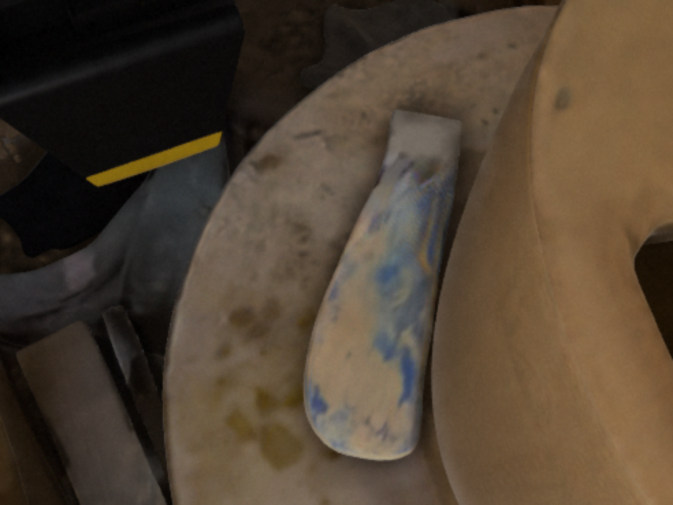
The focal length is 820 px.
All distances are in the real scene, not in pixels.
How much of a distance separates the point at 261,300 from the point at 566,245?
223mm

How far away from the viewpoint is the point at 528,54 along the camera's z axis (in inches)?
18.68

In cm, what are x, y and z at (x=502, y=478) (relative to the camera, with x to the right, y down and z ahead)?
(5.5, 7.4, 27.0)

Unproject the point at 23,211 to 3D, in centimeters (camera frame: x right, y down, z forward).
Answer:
(-23.7, -3.1, 62.6)

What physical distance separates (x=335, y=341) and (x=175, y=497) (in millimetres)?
101

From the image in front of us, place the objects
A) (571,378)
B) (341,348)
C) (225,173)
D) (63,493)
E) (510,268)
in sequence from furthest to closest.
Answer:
(225,173) → (63,493) → (341,348) → (510,268) → (571,378)

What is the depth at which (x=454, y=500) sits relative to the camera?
37.8 centimetres

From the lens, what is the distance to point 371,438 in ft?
1.229

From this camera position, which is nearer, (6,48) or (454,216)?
(6,48)

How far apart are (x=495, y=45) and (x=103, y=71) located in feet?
1.107

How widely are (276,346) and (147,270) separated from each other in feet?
0.700

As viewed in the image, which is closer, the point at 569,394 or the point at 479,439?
the point at 569,394

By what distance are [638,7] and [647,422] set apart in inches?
4.81

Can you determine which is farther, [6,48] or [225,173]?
[225,173]

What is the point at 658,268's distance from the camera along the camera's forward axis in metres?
0.397

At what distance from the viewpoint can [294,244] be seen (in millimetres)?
422

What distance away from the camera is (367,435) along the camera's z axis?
375mm

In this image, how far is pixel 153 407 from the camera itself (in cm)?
55.2

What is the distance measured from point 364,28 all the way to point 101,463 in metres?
0.411

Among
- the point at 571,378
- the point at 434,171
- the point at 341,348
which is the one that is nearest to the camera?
the point at 571,378

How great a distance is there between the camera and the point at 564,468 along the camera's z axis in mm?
221

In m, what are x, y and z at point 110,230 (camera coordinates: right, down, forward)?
(-0.164, -0.016, 0.596)

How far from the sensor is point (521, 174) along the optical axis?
22.3 cm
